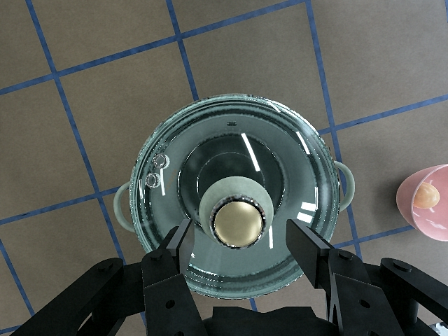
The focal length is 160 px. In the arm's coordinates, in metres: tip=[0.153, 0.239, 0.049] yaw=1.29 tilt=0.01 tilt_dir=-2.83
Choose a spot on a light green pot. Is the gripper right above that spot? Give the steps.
Light green pot: at (345, 203)
Where the gripper would land: (239, 224)
Error right in the image ≈ 0.144 m
Error up in the image ≈ -0.007 m (measured parallel to the ground, though from here the point appears above the landing spot)
Image right, in the arm's axes = (cos(yaw), sin(yaw)) = (cos(1.29), sin(1.29)) = (0.277, 0.961)
Image up, in the arm's axes = (-sin(yaw), cos(yaw)) = (-0.961, 0.277)
Move = error right × image right + error up × image up = 0.144 × (0.277, 0.961) + (-0.007) × (-0.961, 0.277) = (0.047, 0.136) m
Target = tip + move = (0.153, 0.239) + (0.047, 0.136) = (0.200, 0.375) m
Distance to move = √(0.047² + 0.136²) = 0.144 m
Lined up (within 0.02 m)? 0.144 ≥ 0.02, so no
